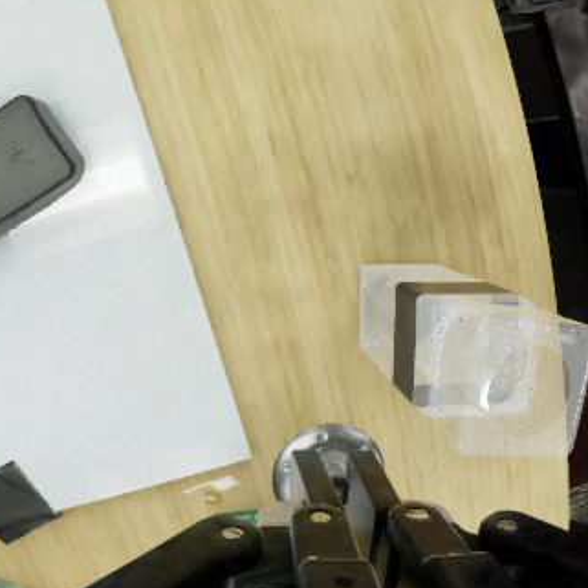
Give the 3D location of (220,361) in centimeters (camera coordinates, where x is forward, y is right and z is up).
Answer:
(32.8, -3.8, -3.6)

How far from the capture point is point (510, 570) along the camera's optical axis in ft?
0.369

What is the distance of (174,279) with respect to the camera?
0.318 metres

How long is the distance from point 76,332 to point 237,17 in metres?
0.185

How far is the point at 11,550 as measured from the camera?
0.334 metres

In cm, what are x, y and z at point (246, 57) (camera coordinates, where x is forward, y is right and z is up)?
(30.9, -2.2, 12.2)

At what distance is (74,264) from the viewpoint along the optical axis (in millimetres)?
310

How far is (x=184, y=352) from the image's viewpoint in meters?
0.325

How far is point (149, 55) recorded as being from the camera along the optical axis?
30.2 centimetres

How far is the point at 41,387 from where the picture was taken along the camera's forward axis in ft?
1.041

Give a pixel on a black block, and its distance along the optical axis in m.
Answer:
[41, 171], 0.272 m

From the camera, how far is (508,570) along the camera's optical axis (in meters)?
0.112
